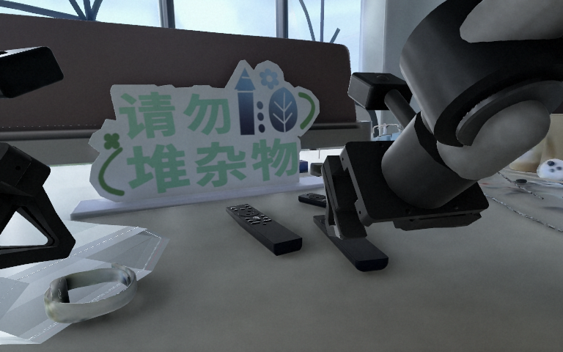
the spot at pixel (229, 113) z-depth: 60.3 centimetres.
the spot at pixel (286, 243) → the black remote control at (267, 226) length: 5.7 centimetres.
less depth (the spot at pixel (263, 160) vs the black remote control at (267, 226)): The black remote control at (267, 226).
